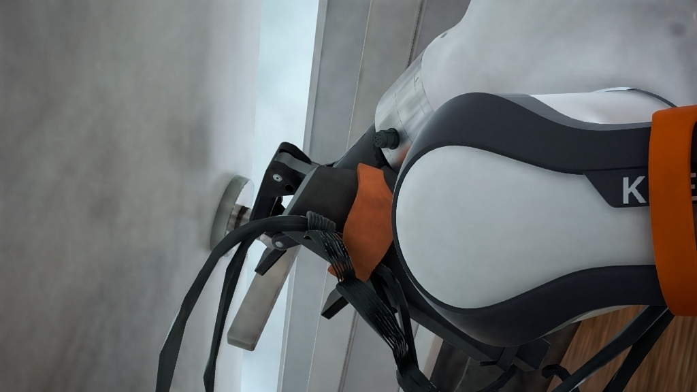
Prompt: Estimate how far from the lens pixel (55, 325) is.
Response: 48.0 centimetres

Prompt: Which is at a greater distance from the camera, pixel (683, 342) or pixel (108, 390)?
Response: Pixel (683, 342)

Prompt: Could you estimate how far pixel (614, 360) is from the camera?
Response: 185.3 centimetres

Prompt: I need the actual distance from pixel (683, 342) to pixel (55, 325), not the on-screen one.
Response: 165.7 centimetres

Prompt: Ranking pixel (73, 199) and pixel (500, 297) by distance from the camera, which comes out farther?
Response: Pixel (73, 199)

